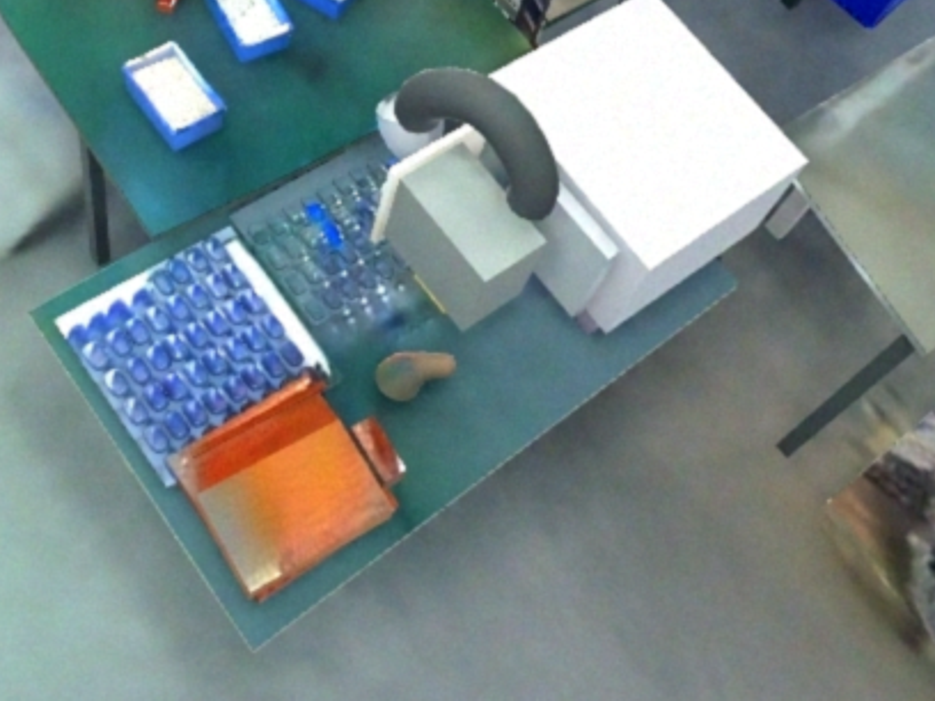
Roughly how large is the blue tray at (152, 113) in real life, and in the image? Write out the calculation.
Real size ≈ 17.5 cm
Edges: (143, 55), (204, 135)
Size in the image = √((204 − 143)² + (135 − 55)²) = 101 px
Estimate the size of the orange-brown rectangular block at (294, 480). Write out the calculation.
Real size ≈ 29.9 cm
Edges: (211, 532), (380, 428)
Size in the image = √((380 − 211)² + (532 − 428)²) = 198 px
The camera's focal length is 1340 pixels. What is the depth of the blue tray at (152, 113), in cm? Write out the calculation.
Distance = focal length × real size ÷ size in the image = 1340 × 17.5 ÷ 101 = 232.2 cm
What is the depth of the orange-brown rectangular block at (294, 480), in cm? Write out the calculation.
Distance = focal length × real size ÷ size in the image = 1340 × 29.9 ÷ 198 = 202.4 cm
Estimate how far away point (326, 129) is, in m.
2.414
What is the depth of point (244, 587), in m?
1.991
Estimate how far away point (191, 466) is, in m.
2.073
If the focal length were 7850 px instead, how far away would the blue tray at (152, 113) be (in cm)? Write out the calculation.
Distance = focal length × real size ÷ size in the image = 7850 × 17.5 ÷ 101 = 1360.1 cm
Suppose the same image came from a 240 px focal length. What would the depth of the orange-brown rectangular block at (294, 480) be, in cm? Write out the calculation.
Distance = focal length × real size ÷ size in the image = 240 × 29.9 ÷ 198 = 36.2 cm
